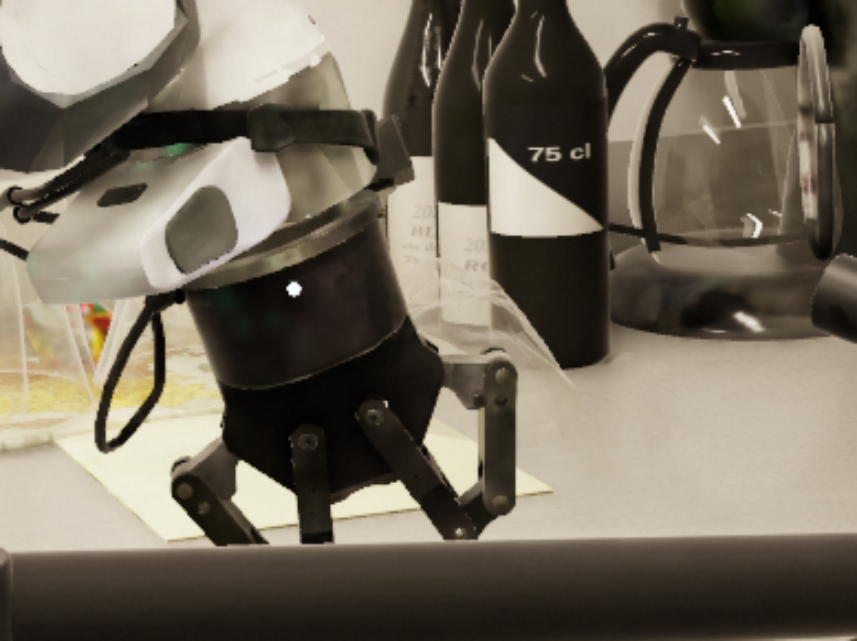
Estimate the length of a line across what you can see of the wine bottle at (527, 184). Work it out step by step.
Physical size: about 7.4 cm
Opposite edges: (484, 186), (607, 183)
Size in pixels = sqrt((607 - 484)^2 + (186 - 183)^2) = 123 px
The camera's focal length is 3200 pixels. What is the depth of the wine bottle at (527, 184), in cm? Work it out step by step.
Depth = focal length * physical size / size in pixels = 3200 * 7.4 / 123 = 192.5 cm
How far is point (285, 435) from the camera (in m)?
1.151
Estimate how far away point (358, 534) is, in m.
1.613
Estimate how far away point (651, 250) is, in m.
2.043
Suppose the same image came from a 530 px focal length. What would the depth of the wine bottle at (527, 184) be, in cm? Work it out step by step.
Depth = focal length * physical size / size in pixels = 530 * 7.4 / 123 = 31.9 cm
